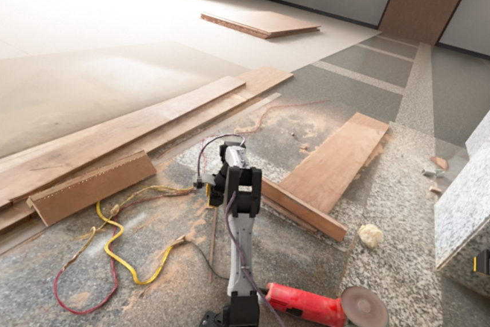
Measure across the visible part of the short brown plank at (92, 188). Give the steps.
Real span ≈ 10.7 cm
Edge pixels: (85, 173), (98, 201)
Apparent span = √((98 − 85)² + (201 − 173)²) = 31 px
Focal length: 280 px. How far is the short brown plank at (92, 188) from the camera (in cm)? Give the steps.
Depth = focal length × real span ÷ apparent span = 280 × 10.7 ÷ 31 = 96.6 cm
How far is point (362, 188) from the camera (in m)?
1.40
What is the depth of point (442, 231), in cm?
115.5
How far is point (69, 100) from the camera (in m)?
1.54
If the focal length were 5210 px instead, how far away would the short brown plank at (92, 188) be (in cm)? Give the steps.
Depth = focal length × real span ÷ apparent span = 5210 × 10.7 ÷ 31 = 1798.3 cm
